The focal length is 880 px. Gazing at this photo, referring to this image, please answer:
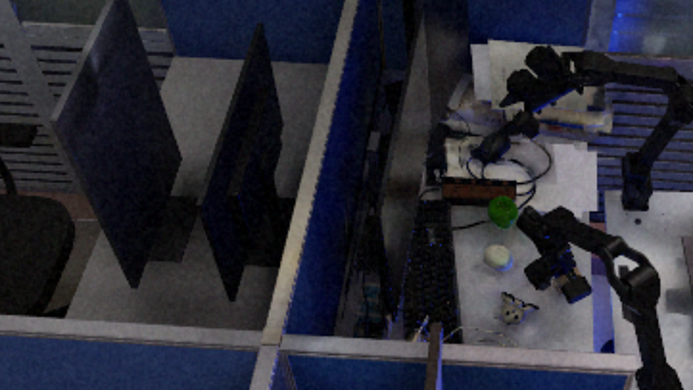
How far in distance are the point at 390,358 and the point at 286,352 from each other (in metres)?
0.179

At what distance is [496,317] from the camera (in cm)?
203.9

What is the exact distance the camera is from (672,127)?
6.484 ft

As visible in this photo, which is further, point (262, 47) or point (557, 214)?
point (262, 47)

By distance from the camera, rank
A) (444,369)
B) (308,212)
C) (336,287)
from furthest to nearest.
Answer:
(336,287), (308,212), (444,369)

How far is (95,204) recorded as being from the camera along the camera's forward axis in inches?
75.84

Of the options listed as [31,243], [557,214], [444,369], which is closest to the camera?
[444,369]

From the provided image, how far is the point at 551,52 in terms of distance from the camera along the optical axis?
6.172 feet

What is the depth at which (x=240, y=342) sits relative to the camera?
60.47 inches

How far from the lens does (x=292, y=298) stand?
5.293ft

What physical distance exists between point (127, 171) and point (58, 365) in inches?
20.83

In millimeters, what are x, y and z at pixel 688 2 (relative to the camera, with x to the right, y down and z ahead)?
(944, -533, 2346)

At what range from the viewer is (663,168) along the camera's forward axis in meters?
2.825

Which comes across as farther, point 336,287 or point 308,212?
point 336,287

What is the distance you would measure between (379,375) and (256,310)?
632 mm

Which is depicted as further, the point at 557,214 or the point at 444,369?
the point at 557,214

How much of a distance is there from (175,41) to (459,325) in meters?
1.274

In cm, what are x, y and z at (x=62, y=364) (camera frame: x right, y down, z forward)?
(-50.9, 30.7, 167.4)

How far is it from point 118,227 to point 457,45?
1022 millimetres

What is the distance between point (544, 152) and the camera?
236.1 cm

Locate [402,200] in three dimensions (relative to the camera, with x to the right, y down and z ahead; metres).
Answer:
(0.121, 0.013, 1.881)

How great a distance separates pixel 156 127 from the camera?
221.4cm

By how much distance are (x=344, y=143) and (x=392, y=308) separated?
16.62 inches
